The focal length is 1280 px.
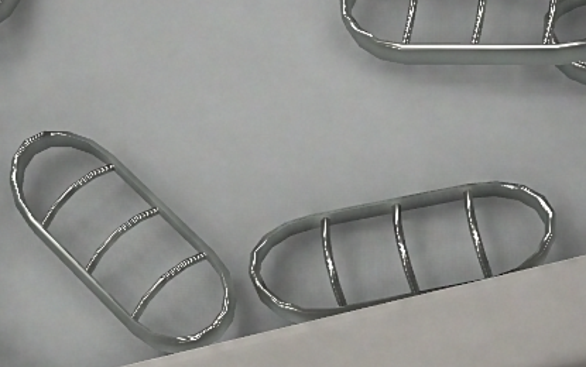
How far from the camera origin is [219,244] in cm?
23.9

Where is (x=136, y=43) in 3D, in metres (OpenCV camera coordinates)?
(-0.032, -0.028, 0.260)

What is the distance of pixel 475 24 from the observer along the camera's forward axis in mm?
243

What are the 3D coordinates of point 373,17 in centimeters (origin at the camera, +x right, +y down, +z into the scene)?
(1.6, -3.3, 25.8)

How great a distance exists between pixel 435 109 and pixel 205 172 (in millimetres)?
45

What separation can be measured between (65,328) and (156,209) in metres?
0.027

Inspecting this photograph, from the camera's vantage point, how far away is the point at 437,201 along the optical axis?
9.28 inches

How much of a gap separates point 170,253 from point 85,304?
1.8cm

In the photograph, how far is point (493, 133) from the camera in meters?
0.244

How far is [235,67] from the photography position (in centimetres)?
25.6

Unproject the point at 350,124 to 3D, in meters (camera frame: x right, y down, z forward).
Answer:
(0.011, -0.011, 0.248)

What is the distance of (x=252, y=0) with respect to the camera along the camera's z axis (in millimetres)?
262

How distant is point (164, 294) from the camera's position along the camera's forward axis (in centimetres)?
23.5

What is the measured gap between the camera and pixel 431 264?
23.4cm

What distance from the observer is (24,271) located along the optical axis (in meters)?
0.239
